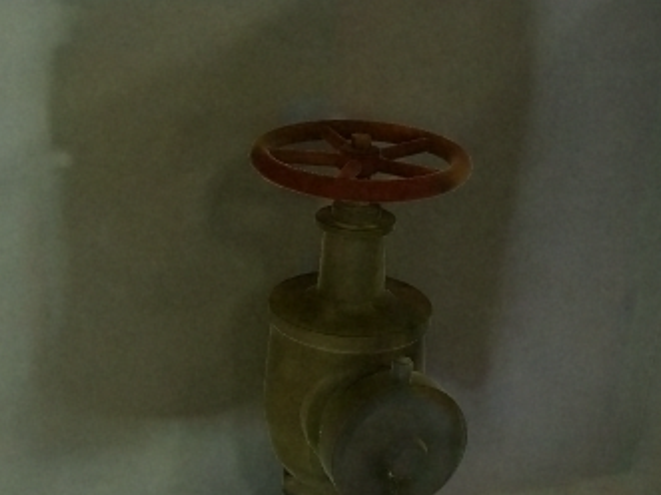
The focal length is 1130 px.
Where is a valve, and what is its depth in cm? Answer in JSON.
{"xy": [330, 422], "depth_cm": 66.1}
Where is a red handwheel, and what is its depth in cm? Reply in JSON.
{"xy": [454, 154], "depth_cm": 67.6}
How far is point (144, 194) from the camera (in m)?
0.762
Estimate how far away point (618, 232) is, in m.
0.894
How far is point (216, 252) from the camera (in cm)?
79.5
